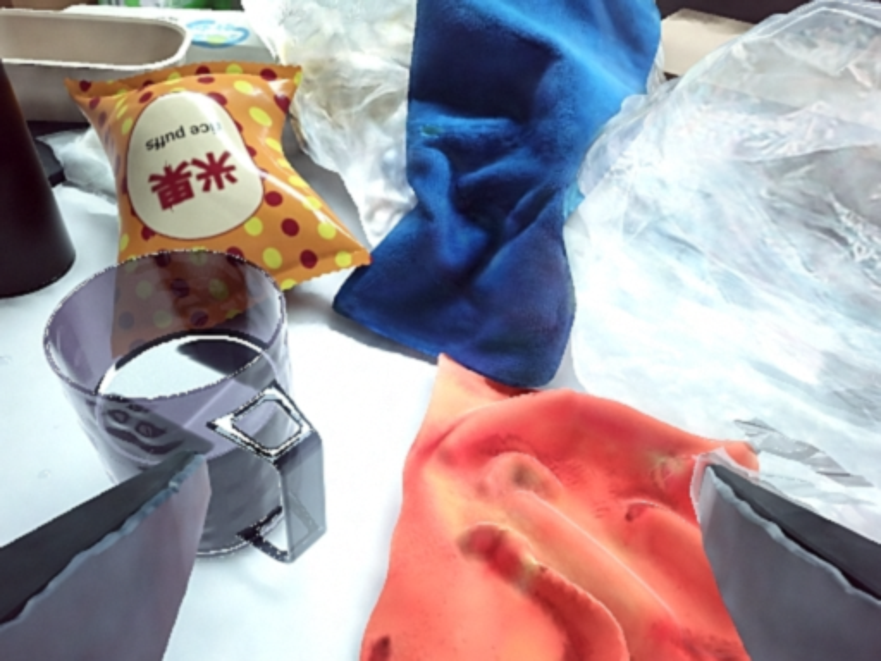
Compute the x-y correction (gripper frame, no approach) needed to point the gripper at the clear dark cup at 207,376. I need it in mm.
95 millimetres left; 43 millimetres down
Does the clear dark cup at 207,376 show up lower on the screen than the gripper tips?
no
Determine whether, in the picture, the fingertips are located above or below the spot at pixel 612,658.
above
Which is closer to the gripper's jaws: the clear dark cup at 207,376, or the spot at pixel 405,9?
the clear dark cup at 207,376
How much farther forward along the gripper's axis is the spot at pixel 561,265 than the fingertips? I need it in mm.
221 millimetres
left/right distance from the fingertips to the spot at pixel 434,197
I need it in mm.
6 millimetres left
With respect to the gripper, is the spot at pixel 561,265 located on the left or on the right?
right
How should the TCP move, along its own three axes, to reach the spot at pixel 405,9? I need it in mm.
25 millimetres left; 106 millimetres up; 357 millimetres forward
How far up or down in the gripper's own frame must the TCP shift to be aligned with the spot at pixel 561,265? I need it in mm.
23 millimetres down
